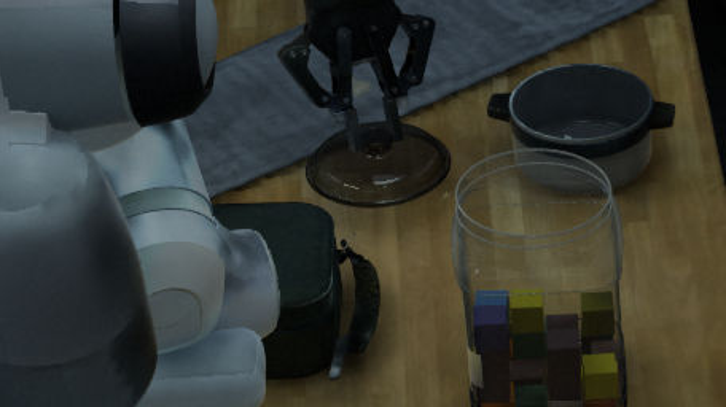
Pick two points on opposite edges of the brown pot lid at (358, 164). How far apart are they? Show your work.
Real size ≈ 12.4 cm
Edge pixels: (307, 164), (450, 164)
Apparent size = 450 - 307 = 143 px
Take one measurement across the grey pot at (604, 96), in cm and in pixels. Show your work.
Real size ≈ 12.9 cm
Edge pixels: (516, 87), (651, 142)
Apparent size = √((651 - 516)² + (142 - 87)²) = 146 px
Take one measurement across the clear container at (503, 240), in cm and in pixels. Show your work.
Real size ≈ 11.9 cm
Edge pixels: (462, 293), (619, 288)
Apparent size = √((619 - 462)² + (293 - 288)²) = 157 px
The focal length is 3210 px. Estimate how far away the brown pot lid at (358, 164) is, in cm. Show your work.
Depth = focal length · real size / apparent size = 3210 · 12.4 / 143 = 278.3 cm
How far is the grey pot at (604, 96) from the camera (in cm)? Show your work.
Depth = focal length · real size / apparent size = 3210 · 12.9 / 146 = 283.6 cm
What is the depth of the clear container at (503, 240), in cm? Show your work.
Depth = focal length · real size / apparent size = 3210 · 11.9 / 157 = 243.3 cm
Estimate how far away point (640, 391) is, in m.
2.527
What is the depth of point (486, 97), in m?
2.900
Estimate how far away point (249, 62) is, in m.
2.968
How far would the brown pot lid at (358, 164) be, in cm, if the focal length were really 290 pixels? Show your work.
Depth = focal length · real size / apparent size = 290 · 12.4 / 143 = 25.1 cm
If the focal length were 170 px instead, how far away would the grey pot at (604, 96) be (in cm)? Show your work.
Depth = focal length · real size / apparent size = 170 · 12.9 / 146 = 15.0 cm
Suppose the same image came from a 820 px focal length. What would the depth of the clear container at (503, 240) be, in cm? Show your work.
Depth = focal length · real size / apparent size = 820 · 11.9 / 157 = 62.2 cm
